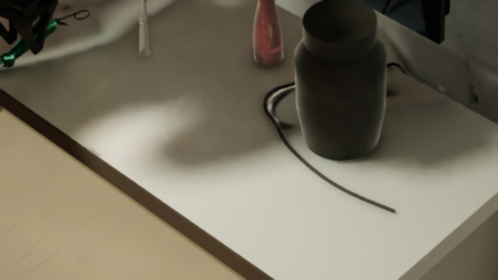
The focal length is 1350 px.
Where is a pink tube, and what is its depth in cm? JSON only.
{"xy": [266, 29], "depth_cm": 166.2}
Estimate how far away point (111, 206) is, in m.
2.584
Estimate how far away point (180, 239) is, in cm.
251.1
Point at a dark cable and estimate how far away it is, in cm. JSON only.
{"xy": [372, 203], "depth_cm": 151.5}
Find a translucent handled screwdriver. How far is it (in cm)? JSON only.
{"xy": [145, 40], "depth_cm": 173.5}
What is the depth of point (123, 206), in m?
2.583
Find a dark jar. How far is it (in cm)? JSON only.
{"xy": [355, 113], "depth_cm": 151.1}
